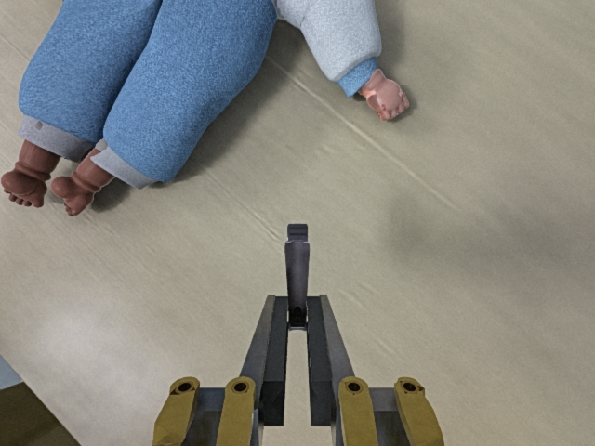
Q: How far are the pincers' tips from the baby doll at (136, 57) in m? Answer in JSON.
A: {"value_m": 0.288}
